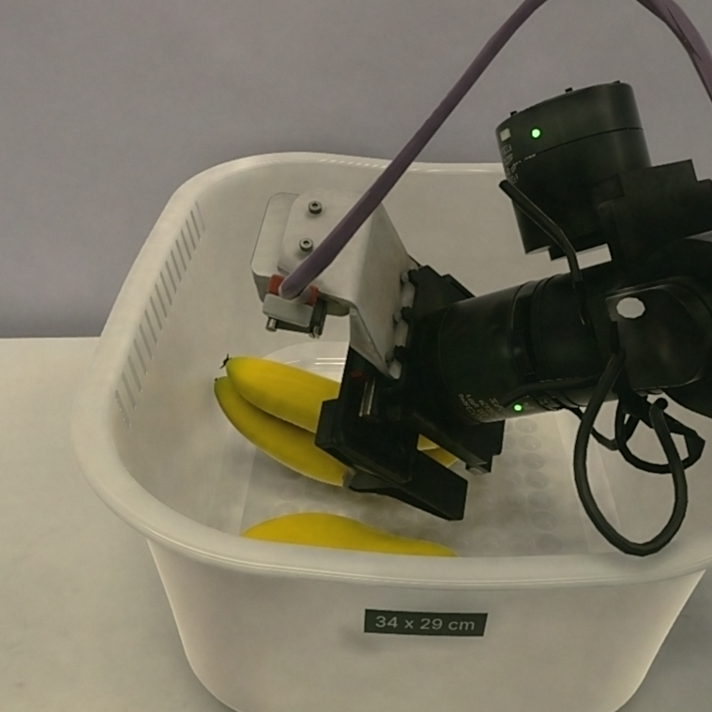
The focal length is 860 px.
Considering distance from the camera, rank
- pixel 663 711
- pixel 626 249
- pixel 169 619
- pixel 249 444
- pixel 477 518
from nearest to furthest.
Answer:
1. pixel 626 249
2. pixel 663 711
3. pixel 169 619
4. pixel 477 518
5. pixel 249 444

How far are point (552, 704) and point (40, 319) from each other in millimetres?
461

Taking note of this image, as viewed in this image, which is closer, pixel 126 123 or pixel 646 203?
pixel 646 203

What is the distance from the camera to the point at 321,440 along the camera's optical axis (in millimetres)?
365

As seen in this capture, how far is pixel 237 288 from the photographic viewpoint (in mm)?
554

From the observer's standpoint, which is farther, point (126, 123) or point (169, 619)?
point (126, 123)

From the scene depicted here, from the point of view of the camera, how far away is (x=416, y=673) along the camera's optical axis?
1.125 feet

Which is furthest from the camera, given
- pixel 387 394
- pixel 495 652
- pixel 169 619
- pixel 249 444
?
pixel 249 444

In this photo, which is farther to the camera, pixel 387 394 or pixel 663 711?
pixel 663 711

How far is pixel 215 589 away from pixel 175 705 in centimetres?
11.4

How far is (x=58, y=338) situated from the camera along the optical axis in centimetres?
64.5

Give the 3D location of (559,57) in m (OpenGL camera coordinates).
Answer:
(0.131, 0.191, -0.557)

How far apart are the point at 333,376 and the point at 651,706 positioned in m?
0.300

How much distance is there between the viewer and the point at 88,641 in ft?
1.401

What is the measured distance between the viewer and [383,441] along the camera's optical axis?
0.379m

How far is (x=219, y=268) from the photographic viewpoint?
528mm

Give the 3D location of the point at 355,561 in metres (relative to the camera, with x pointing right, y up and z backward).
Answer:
(0.000, -0.069, -0.287)

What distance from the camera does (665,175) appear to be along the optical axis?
309 mm

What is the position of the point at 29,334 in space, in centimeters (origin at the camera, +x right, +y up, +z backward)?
(-24.2, 1.6, -65.3)

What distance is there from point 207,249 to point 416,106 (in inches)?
6.79

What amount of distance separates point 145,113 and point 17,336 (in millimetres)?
204

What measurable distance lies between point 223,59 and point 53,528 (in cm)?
29.9

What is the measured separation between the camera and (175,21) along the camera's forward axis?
53.1cm
